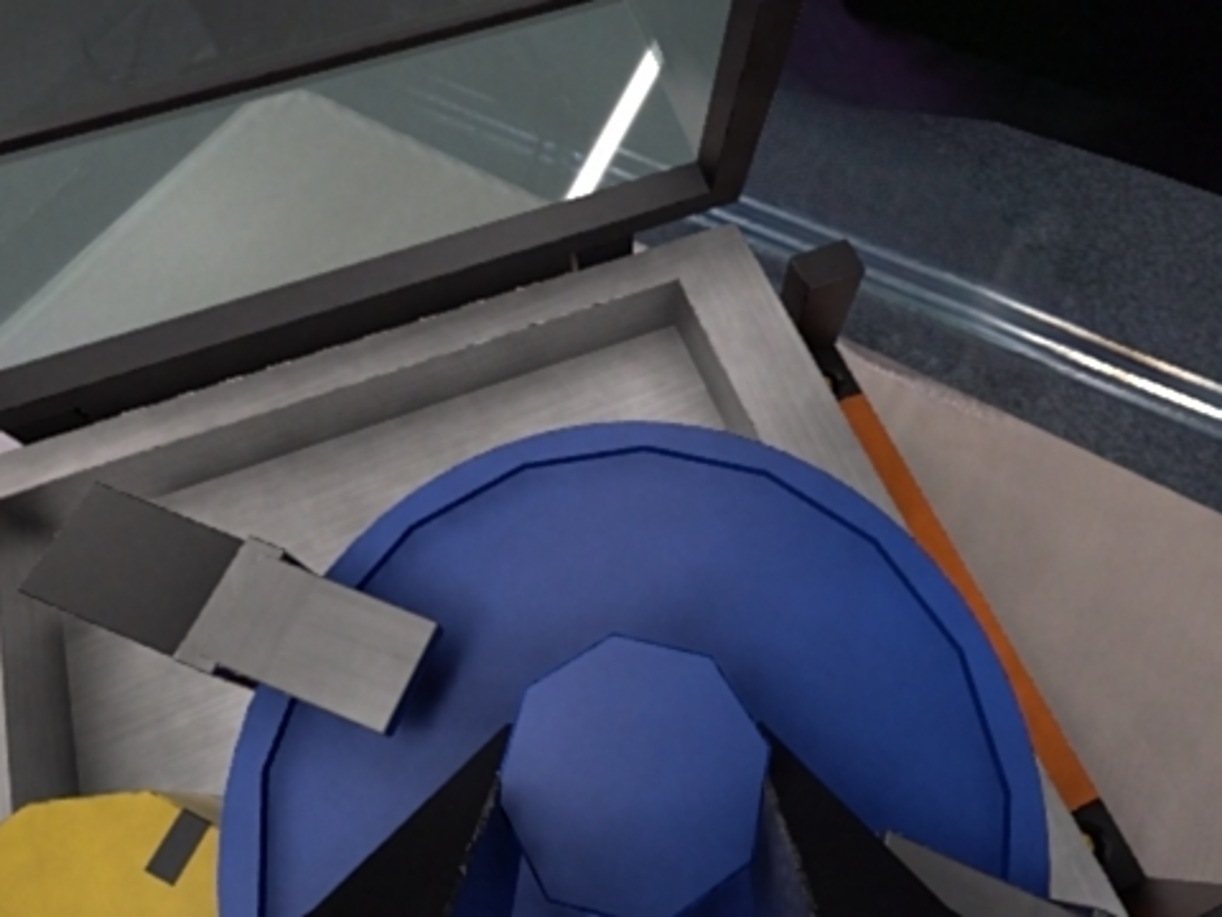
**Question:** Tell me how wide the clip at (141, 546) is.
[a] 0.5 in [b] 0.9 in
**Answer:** [a]

